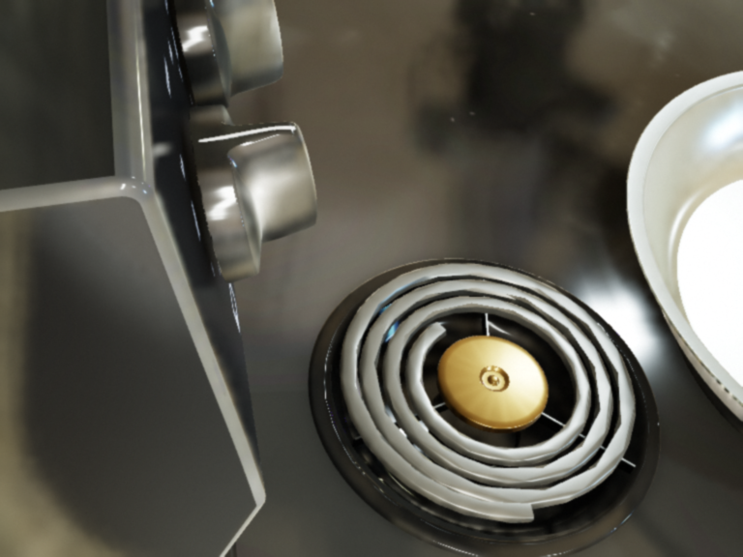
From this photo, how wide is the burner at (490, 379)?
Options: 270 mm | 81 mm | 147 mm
147 mm
